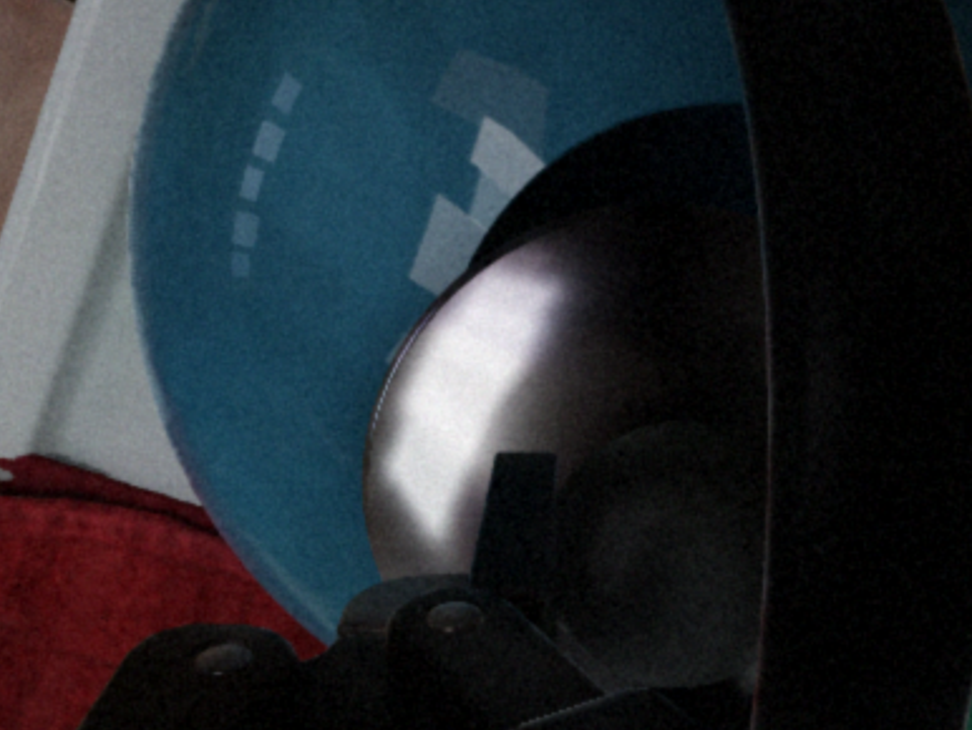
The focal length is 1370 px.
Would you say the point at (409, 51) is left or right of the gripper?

Left.

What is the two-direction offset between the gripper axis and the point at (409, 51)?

58 millimetres left / 46 millimetres up.

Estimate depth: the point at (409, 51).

204 millimetres.

